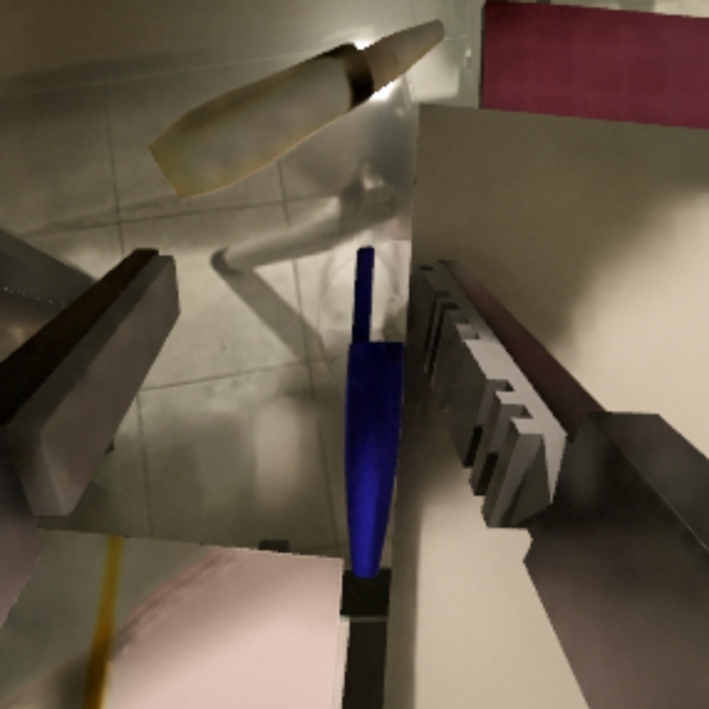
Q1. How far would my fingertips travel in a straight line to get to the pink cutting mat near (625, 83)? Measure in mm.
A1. 84 millimeters

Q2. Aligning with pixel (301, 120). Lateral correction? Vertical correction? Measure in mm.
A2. right 0 millimeters; up 25 millimeters

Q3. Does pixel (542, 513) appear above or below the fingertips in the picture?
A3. below

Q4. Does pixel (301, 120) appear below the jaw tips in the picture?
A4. no

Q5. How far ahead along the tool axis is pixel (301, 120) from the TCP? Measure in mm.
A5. 21 millimeters

